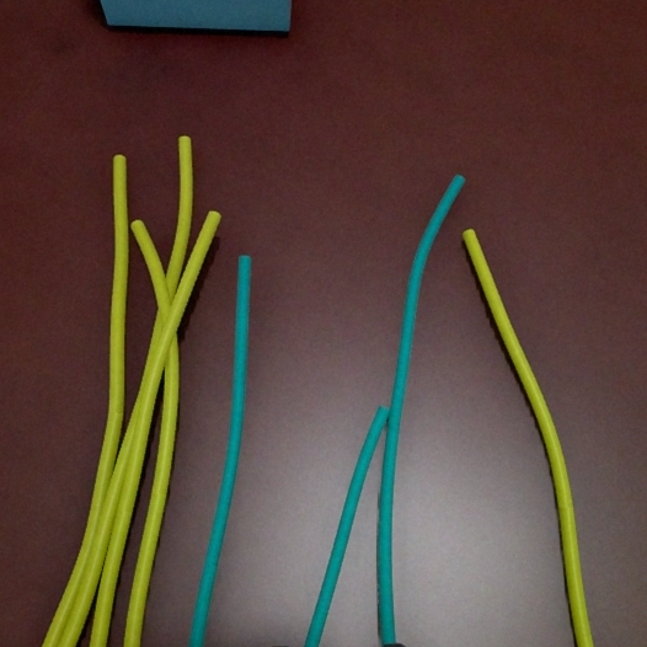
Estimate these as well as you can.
**Determine whether point column 190, row 639 is positioned farther from the camera than point column 105, row 327.**
No

**Can you tell if the teal wire at column 385, row 561 is closer to the camera than point column 204, row 89?**
Yes

**distance point column 105, row 327 and point column 190, row 639
I need it in cm.**
6.0

**farther from camera: point column 626, row 345 than point column 520, row 12?**
No

**how far between point column 204, row 89 and the teal wire at column 385, row 561
I need it in cm.**
11.2

**distance camera point column 75, row 493
I need it in cm.**
12.5

**Tell me how far it is between point column 626, row 345 and point column 230, row 427. I need it in cm.**
7.9

**From this vantage point, how far off is point column 230, row 427, in cm?**
12.8

